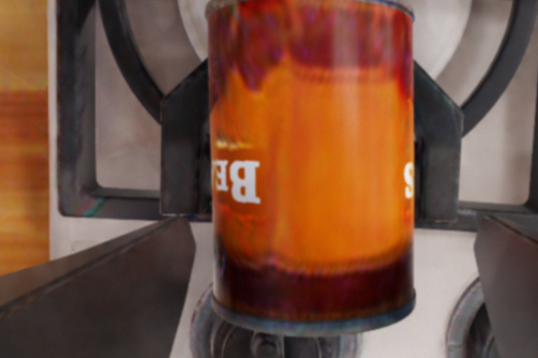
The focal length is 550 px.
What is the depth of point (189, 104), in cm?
13.8
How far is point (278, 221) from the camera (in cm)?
10.1
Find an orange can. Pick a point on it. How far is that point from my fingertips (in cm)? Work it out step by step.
Where the fingertips would meet: at (334, 230), depth ≈ 12.0 cm
Orange can: at (341, 219), depth ≈ 10.1 cm
Ahead = object depth − fingertip depth = 10.1 − 12.0 = -1.9 cm
Right of the fingertips ≈ 0.1 cm
Down from the fingertips ≈ -0.5 cm
Total distance = √(ahead² + right² + down²) = √((-1.9)² + 0.1² + (-0.5)²) = 2.0 cm
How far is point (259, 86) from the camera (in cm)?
10.2
